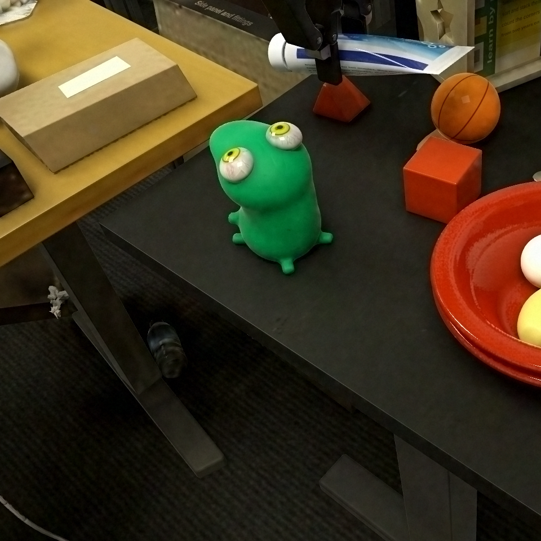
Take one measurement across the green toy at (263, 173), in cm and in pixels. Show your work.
Physical size ≈ 12.0 cm
Edge pixels: (248, 120), (292, 272)
Apparent size = √((292 − 248)² + (272 − 120)²) = 158 px
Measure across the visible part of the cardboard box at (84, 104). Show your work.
Physical size ≈ 16.2 cm
Edge pixels: (18, 140), (170, 59)
Apparent size = √((170 − 18)² + (140 − 59)²) = 172 px
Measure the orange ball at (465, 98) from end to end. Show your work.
Physical size ≈ 6.1 cm
Edge pixels: (465, 72), (465, 144)
Apparent size = 144 − 72 = 72 px
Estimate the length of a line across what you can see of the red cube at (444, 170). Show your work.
Physical size ≈ 6.5 cm
Edge pixels: (431, 219), (452, 142)
Apparent size = √((452 − 431)² + (219 − 142)²) = 80 px
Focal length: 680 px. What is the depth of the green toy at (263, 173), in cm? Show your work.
Distance from the camera = focal length × physical size / apparent size = 680 × 12.0 / 158 = 51.6 cm
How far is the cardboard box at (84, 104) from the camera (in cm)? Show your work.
Distance from the camera = focal length × physical size / apparent size = 680 × 16.2 / 172 = 64.0 cm
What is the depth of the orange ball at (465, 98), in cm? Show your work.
Distance from the camera = focal length × physical size / apparent size = 680 × 6.1 / 72 = 57.6 cm
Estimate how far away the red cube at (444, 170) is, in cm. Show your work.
Distance from the camera = focal length × physical size / apparent size = 680 × 6.5 / 80 = 55.2 cm
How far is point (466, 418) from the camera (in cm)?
43.8
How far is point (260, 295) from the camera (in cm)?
53.2
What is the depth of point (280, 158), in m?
0.484
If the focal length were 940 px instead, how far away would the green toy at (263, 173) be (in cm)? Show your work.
Distance from the camera = focal length × physical size / apparent size = 940 × 12.0 / 158 = 71.4 cm
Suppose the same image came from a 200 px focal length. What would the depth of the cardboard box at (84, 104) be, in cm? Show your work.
Distance from the camera = focal length × physical size / apparent size = 200 × 16.2 / 172 = 18.8 cm
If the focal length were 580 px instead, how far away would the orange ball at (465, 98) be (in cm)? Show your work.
Distance from the camera = focal length × physical size / apparent size = 580 × 6.1 / 72 = 49.1 cm
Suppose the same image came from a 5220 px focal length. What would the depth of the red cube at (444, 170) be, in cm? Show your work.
Distance from the camera = focal length × physical size / apparent size = 5220 × 6.5 / 80 = 424.1 cm
